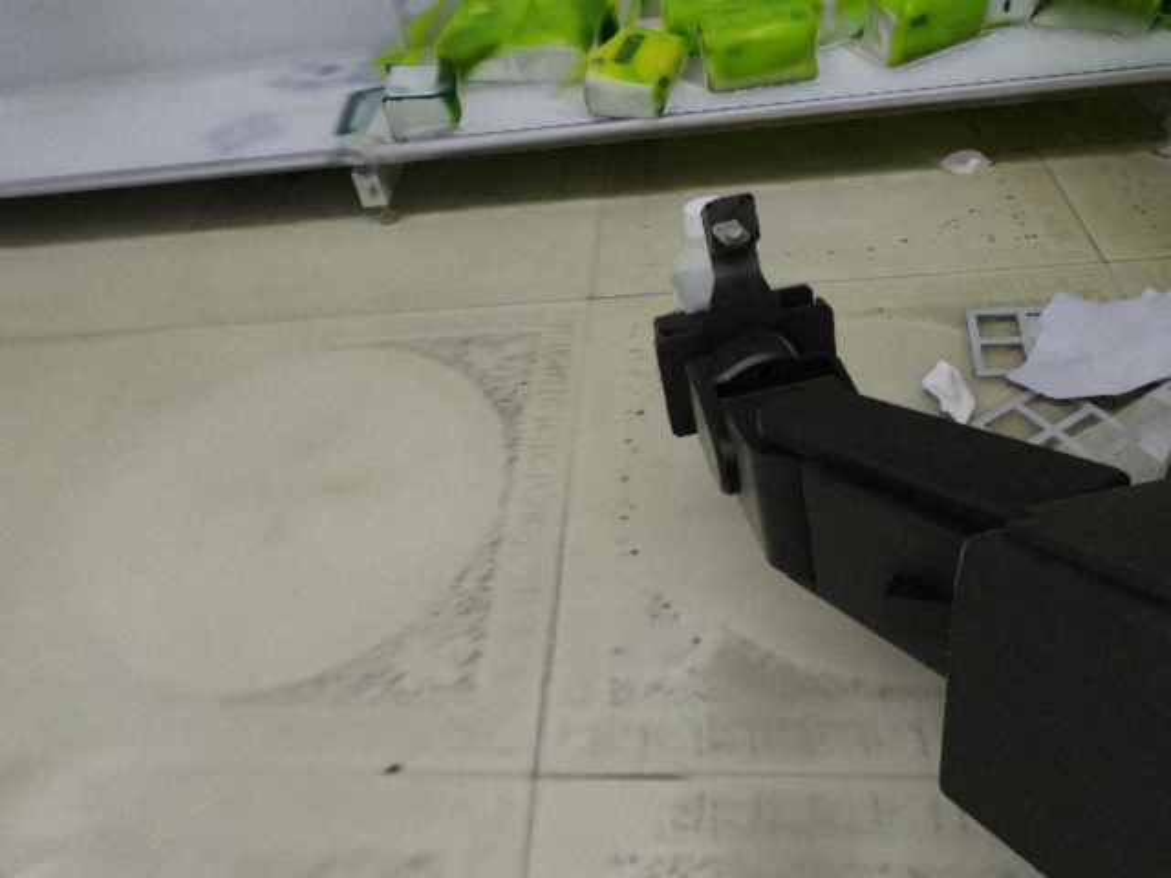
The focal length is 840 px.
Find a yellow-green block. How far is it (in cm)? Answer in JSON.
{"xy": [641, 75], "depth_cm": 87.6}
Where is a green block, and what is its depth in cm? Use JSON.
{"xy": [730, 53], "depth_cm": 87.1}
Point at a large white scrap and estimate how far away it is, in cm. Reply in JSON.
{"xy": [1076, 339], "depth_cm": 71.5}
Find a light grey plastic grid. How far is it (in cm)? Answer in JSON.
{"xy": [972, 328], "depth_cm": 76.1}
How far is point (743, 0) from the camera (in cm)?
93.1
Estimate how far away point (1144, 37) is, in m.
0.859
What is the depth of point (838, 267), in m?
0.864
